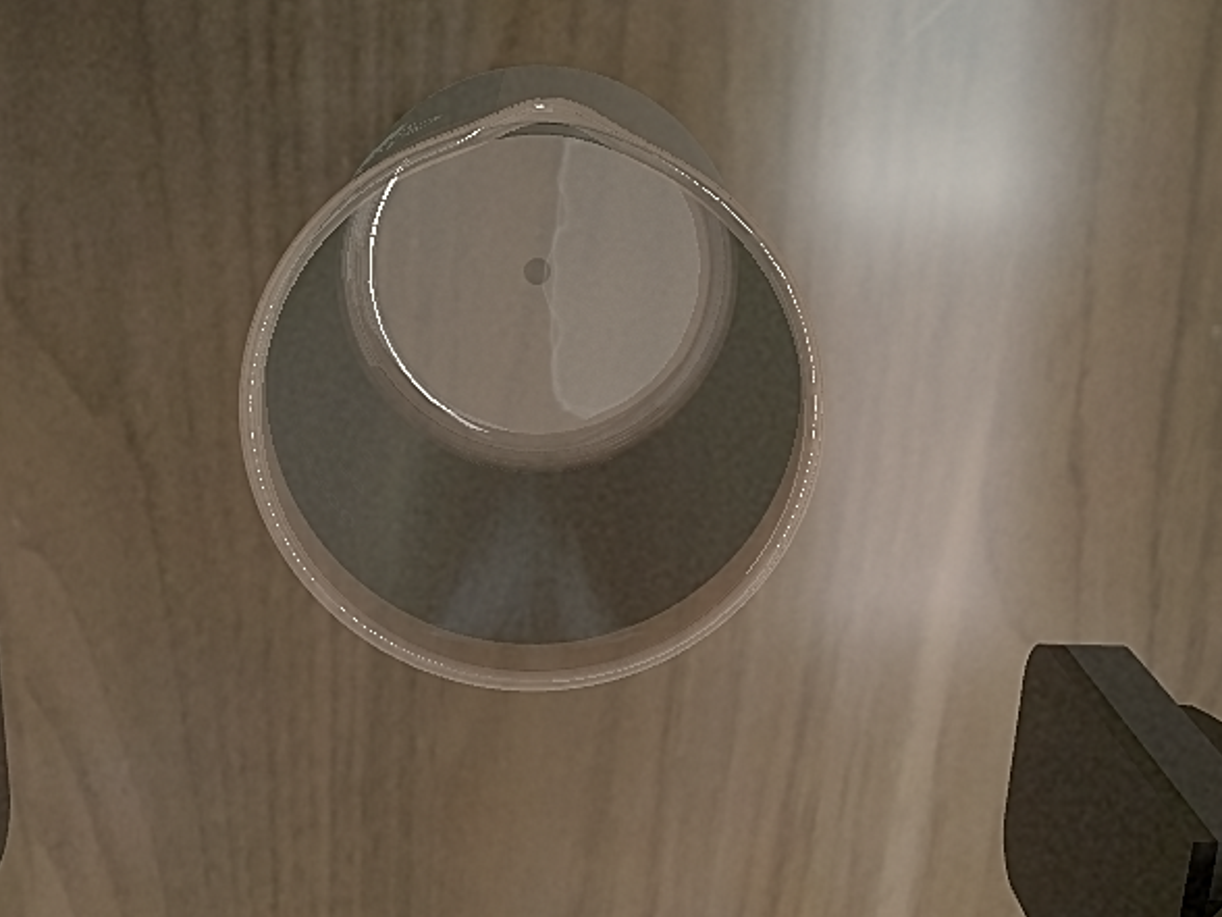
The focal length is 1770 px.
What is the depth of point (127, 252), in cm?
30.6
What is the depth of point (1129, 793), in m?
0.12
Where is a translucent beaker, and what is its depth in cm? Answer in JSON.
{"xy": [549, 433], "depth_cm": 31.4}
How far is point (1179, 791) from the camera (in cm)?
11.6
